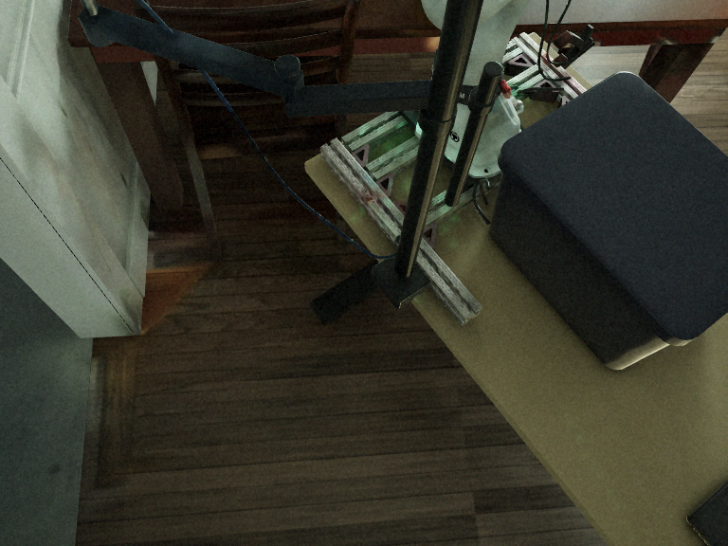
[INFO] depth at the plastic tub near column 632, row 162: 3.3 feet
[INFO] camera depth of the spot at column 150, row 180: 6.3 feet
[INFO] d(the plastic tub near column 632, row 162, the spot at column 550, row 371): 1.2 feet
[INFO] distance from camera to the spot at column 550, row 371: 3.6 feet
